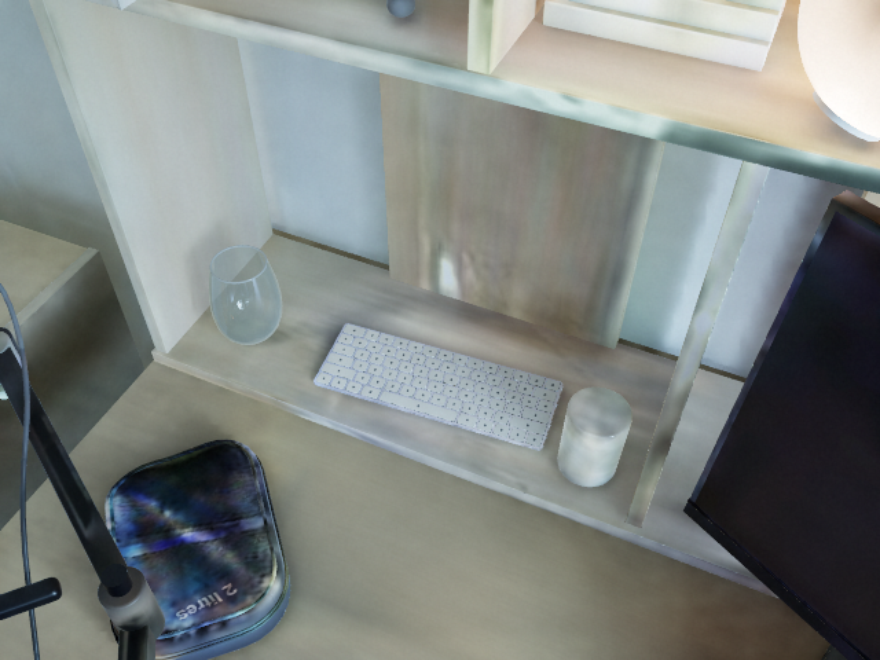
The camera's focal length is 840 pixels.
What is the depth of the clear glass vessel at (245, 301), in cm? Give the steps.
Real size ≈ 11.9 cm
Endpoints: (245, 244), (245, 345)
Size in the image = 345 - 244 = 101 px
Distance from the camera = focal length * real size / size in the image = 840 * 11.9 / 101 = 99.0 cm
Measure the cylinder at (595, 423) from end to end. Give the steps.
Real size ≈ 10.9 cm
Endpoints: (576, 483), (607, 389)
Size in the image = sqrt((607 - 576)^2 + (483 - 389)^2) = 99 px
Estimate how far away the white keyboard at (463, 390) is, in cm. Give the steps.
Real size ≈ 27.6 cm
Endpoints: (330, 351), (552, 417)
Size in the image = sqrt((552 - 330)^2 + (417 - 351)^2) = 232 px
Distance from the camera = focal length * real size / size in the image = 840 * 27.6 / 232 = 99.9 cm
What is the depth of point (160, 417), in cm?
97.6
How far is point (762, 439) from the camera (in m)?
0.614
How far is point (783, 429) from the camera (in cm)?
59.5
